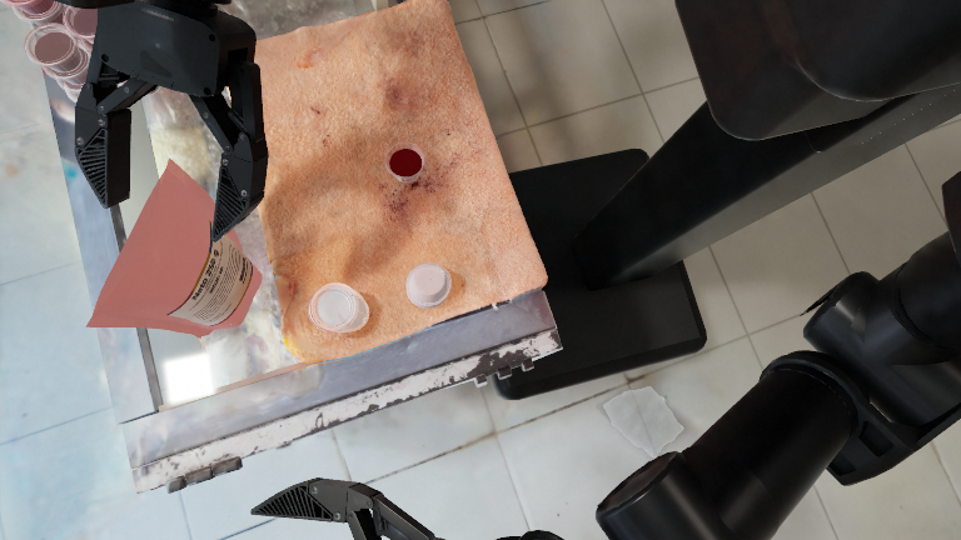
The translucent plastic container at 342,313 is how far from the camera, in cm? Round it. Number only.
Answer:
57
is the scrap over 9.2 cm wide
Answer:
yep
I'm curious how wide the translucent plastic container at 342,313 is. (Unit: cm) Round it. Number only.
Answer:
5
